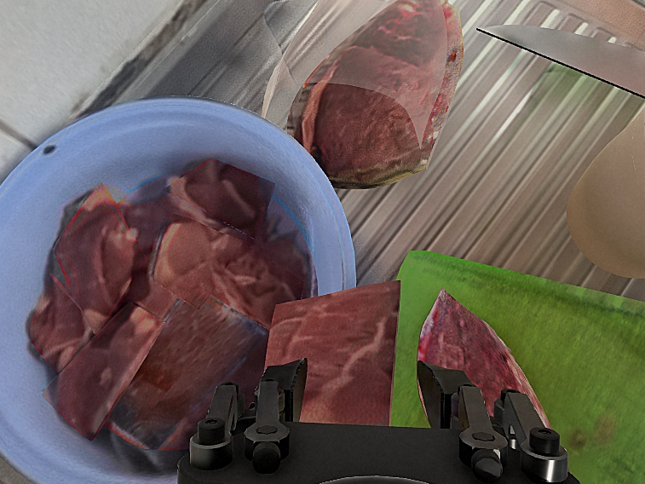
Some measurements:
1. what depth is the knife seen at 635,75 at
[A] 77.3cm
[B] 39.3cm
[C] 20.0cm
B
2. what depth is the clear plastic meat bag seen at 358,51 at
[A] 35.7cm
[B] 9.8cm
[C] 5.1cm
[D] 18.7cm
A
3. what depth is the surface at 406,267 at
[A] 71.8cm
[B] 36.9cm
B
4. what depth is the surface at 532,315 at
[A] 19.1cm
[B] 35.4cm
[C] 5.6cm
[D] 10.3cm
B
5. what depth is the surface at 107,227 at
[A] 52.1cm
[B] 35.3cm
[C] 76.9cm
[D] 23.9cm
B
6. what depth is the surface at 75,344 at
[A] 34.7cm
[B] 16.7cm
A
7. Give me the range from the camera to the surface at 242,364.
[A] 18.1cm
[B] 34.4cm
B
8. Can you tell how much farther the camera is from the surface at 585,182 than from the surface at 446,446?
[A] 36.6cm
[B] 64.6cm
[C] 20.8cm
[D] 11.8cm
C
